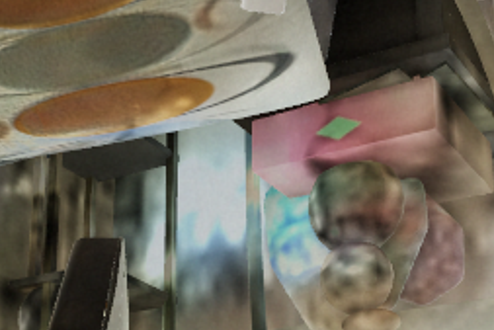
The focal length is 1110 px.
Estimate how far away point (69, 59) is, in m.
1.258
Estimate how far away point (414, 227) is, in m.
1.582
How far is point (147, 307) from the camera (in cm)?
195.8
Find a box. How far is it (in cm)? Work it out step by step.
Pixel: (436, 149)
Edges: (252, 139), (487, 139)
Span in the image = 487 - 252 = 235 px
True span ≈ 35.0 cm
Distance from the camera = focal length * true span / span in the image = 1110 * 35.0 / 235 = 165.3 cm
